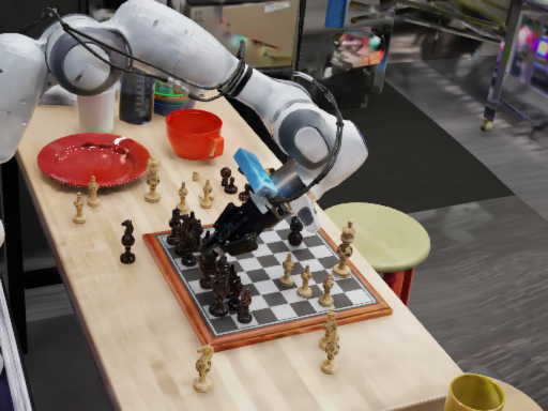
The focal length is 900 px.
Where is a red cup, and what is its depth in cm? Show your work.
Position in the image: (201, 138)
Edge pixels: (166, 134), (220, 134)
Apparent size = 220 - 166 = 54 px
Actual size ≈ 12.8 cm
Depth = focal length * actual size / apparent size = 900 * 12.8 / 54 = 213.3 cm
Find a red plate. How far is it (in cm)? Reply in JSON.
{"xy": [73, 162], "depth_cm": 208.9}
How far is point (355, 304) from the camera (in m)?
1.699
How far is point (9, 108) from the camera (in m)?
1.352
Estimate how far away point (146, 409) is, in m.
1.437
